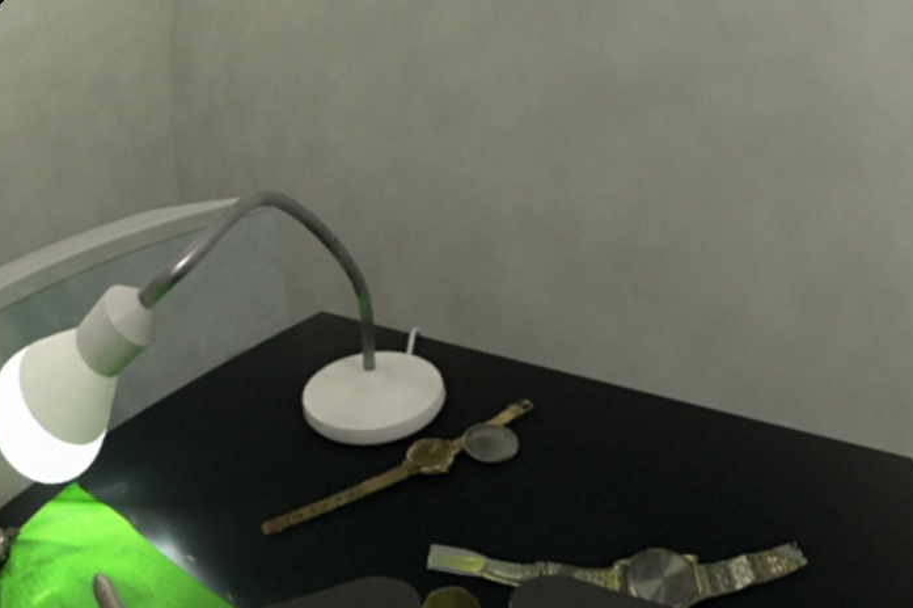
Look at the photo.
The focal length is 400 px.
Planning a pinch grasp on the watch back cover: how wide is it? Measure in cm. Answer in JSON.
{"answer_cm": 3.9}
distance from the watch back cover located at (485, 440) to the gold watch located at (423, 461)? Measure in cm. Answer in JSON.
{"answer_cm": 4.9}
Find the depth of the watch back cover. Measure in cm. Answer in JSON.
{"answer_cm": 27.8}
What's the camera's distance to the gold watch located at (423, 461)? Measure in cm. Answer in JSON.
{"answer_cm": 25.4}
